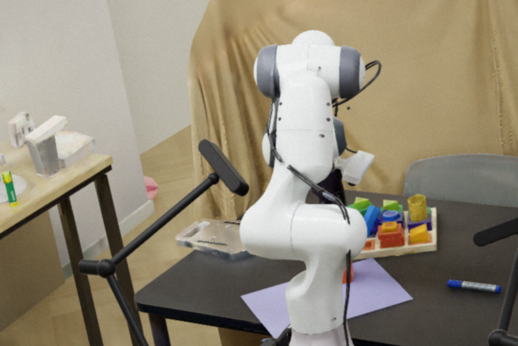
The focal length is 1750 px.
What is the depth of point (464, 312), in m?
3.78
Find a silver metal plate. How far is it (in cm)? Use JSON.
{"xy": [210, 237], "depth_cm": 435.3}
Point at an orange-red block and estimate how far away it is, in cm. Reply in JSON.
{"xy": [385, 244], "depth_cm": 411.4}
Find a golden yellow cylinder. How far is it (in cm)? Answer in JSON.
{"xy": [420, 210], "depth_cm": 415.4}
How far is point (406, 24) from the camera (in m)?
4.44
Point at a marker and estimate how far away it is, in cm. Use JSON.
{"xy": [469, 284], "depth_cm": 386.6}
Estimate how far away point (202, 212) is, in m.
4.55
